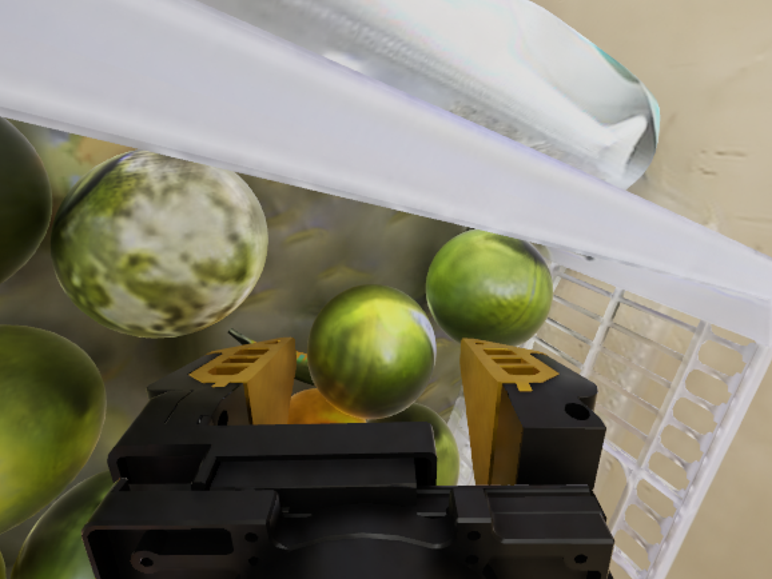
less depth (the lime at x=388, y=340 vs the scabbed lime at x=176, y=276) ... the scabbed lime
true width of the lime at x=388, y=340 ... 56 mm
